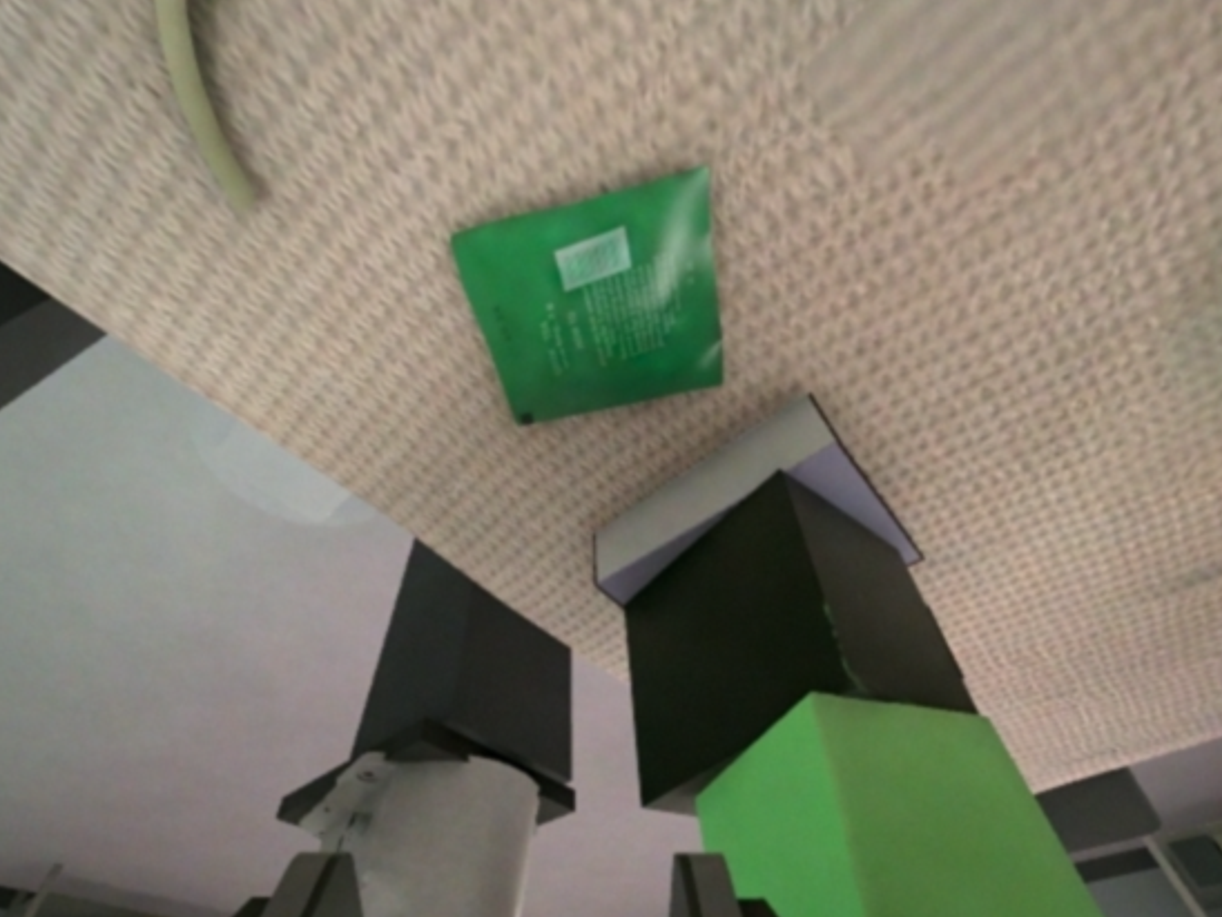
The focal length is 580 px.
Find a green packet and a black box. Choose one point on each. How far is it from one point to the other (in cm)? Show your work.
Green packet: pixel (554, 282), depth ≈ 22.3 cm
Black box: pixel (848, 592), depth ≈ 20.6 cm
Gap in the image plane ≈ 15.6 cm
Depth gap = 22.3 − 20.6 = 1.7 cm
Total distance = √(gap in the image plane² + depth gap²) = √(15.6² + 1.7²) = 15.7 cm
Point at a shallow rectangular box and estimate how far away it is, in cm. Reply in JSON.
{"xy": [641, 538], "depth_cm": 28.6}
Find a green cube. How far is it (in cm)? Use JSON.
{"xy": [913, 851], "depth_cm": 14.6}
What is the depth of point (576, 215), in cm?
20.8
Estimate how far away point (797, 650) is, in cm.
19.0
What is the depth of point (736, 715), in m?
0.200
